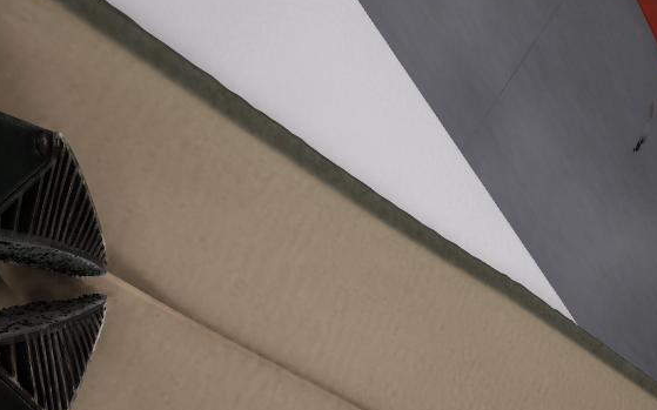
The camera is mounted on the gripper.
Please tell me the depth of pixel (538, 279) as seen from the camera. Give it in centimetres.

38.1

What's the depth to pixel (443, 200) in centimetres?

33.5

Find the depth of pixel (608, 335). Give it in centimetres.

191.3

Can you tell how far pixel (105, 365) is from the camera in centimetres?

22.2

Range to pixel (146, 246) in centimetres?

23.8

